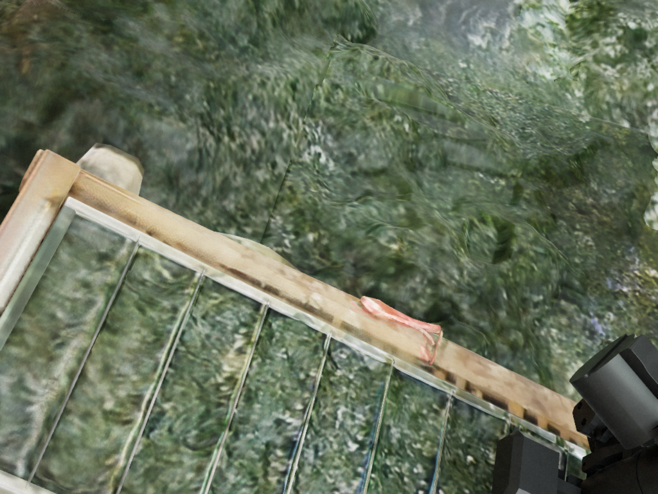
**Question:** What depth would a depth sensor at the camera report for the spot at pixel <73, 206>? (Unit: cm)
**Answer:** 81.5

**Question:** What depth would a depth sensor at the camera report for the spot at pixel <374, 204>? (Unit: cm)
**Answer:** 118.1

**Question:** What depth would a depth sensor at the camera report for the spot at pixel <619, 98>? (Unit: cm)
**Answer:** 140.1

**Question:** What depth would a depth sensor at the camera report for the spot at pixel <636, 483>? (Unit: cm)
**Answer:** 70.8

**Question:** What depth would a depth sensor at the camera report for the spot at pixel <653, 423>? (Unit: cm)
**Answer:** 67.7

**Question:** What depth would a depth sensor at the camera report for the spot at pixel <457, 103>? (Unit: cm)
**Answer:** 135.3

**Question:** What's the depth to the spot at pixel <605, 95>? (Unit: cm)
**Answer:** 140.3

